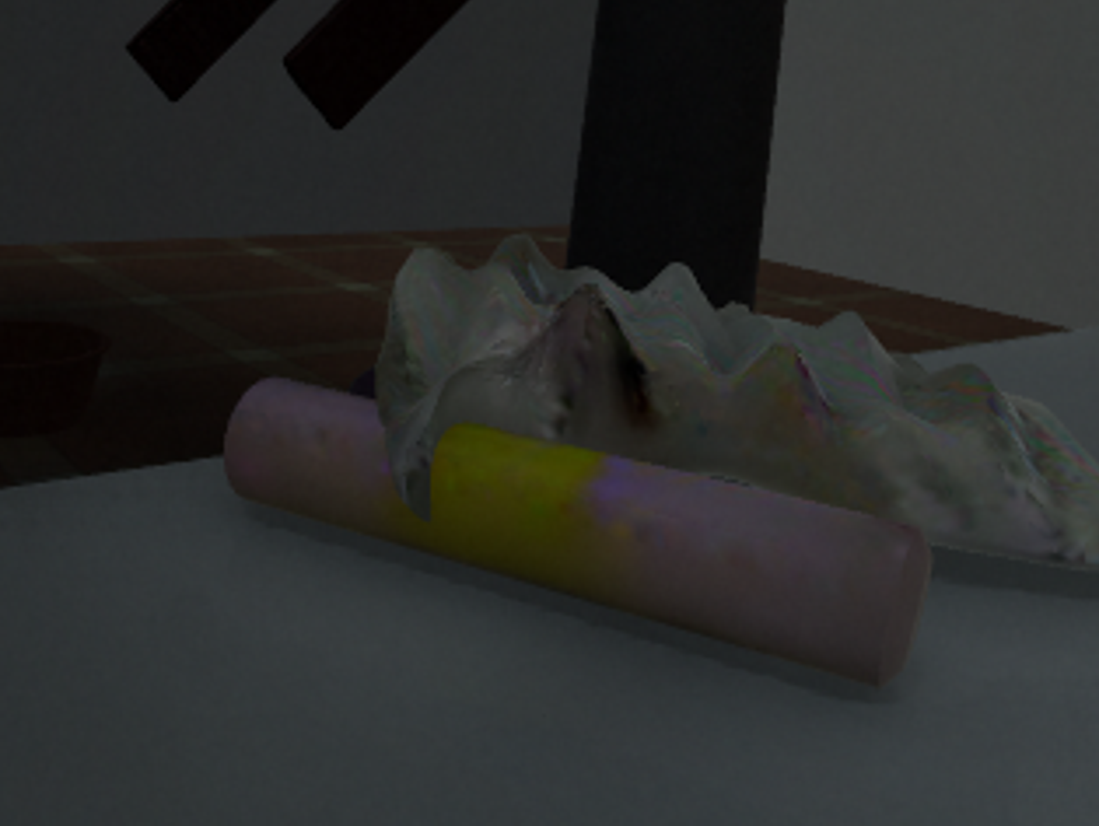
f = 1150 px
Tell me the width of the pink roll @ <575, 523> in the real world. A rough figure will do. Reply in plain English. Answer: About 3 cm.
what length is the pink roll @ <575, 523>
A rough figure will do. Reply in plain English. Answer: It measures roughly 15 cm.
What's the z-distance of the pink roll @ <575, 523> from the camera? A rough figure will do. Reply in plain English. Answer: Somewhere near 23 cm.
